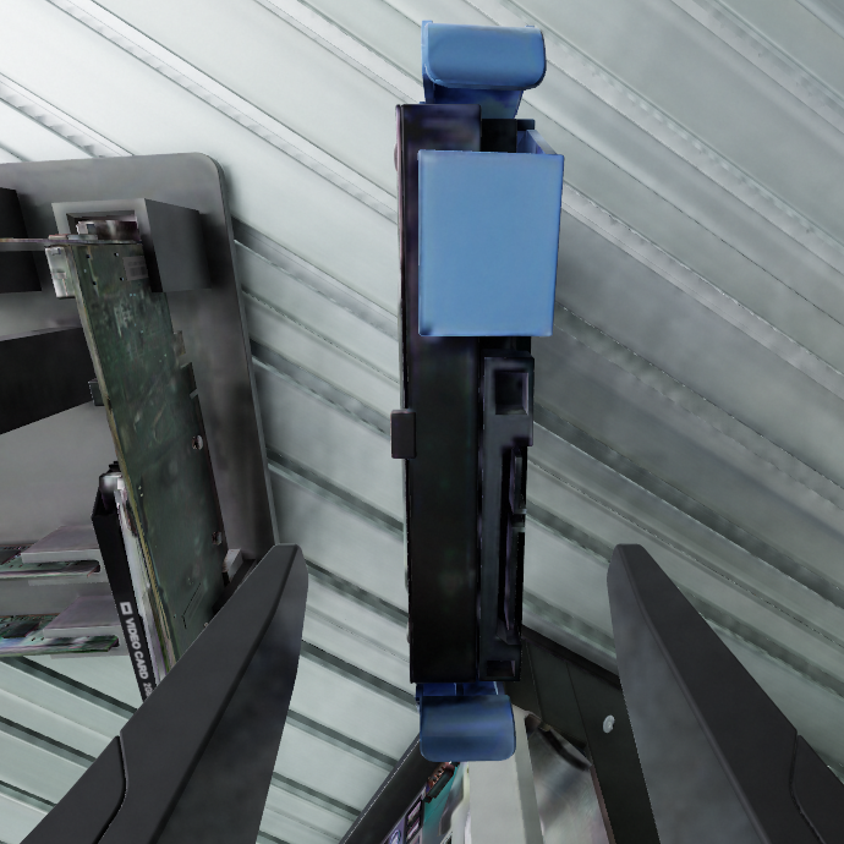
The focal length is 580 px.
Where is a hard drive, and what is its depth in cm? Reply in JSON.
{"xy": [462, 274], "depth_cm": 8.6}
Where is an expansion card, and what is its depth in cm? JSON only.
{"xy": [122, 318], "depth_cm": 17.2}
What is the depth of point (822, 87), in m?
0.221
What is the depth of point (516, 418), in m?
0.097
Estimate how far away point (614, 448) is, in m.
0.258
